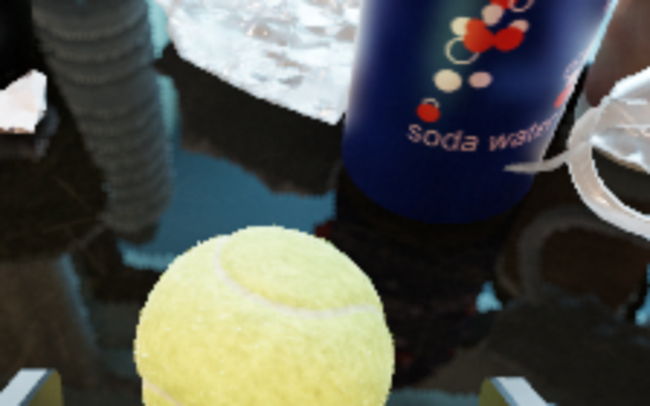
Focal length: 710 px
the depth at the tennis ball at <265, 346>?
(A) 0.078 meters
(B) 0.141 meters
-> (B)
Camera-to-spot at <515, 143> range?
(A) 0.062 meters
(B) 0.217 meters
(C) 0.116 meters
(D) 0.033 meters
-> (B)
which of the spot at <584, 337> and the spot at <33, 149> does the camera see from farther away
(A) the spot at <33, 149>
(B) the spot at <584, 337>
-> (A)
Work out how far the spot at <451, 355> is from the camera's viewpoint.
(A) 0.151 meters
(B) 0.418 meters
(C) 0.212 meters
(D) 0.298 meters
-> (C)
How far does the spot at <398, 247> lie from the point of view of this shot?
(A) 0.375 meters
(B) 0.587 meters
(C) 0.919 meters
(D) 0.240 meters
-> (D)
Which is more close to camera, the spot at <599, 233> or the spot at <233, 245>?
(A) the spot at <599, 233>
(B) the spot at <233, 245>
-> (B)
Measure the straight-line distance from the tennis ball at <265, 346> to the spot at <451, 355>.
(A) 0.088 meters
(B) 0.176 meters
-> (A)
